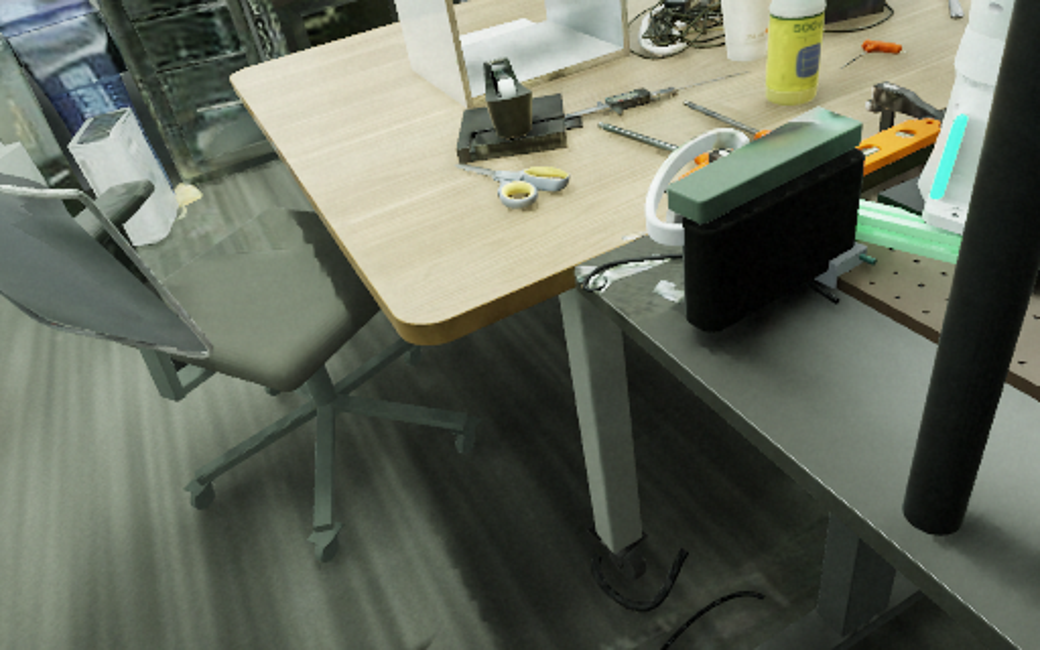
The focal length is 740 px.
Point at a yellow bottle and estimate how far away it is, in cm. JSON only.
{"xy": [795, 49], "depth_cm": 96.3}
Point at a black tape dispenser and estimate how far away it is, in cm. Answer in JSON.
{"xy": [514, 114], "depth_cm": 98.6}
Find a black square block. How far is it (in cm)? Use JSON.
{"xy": [547, 135], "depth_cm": 100.7}
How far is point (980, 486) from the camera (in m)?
0.449
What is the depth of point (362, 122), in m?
1.238
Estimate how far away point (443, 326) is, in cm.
74.0
